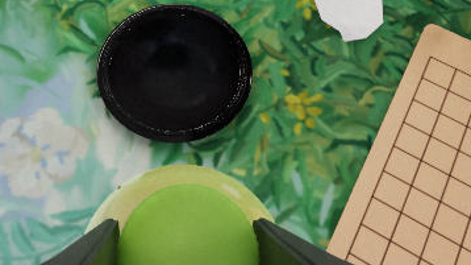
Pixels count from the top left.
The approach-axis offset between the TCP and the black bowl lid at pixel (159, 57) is 28.9 centimeters.
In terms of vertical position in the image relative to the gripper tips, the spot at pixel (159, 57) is further up.
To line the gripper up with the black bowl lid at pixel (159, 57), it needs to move 0.8 centimeters left.
